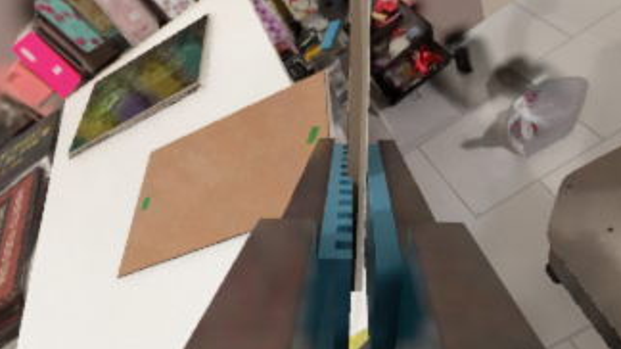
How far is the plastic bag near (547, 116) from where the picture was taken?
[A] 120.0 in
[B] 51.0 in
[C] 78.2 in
B

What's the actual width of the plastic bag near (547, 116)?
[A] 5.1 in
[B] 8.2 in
B

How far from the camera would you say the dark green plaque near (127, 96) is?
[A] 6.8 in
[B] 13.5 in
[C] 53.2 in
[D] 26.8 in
D

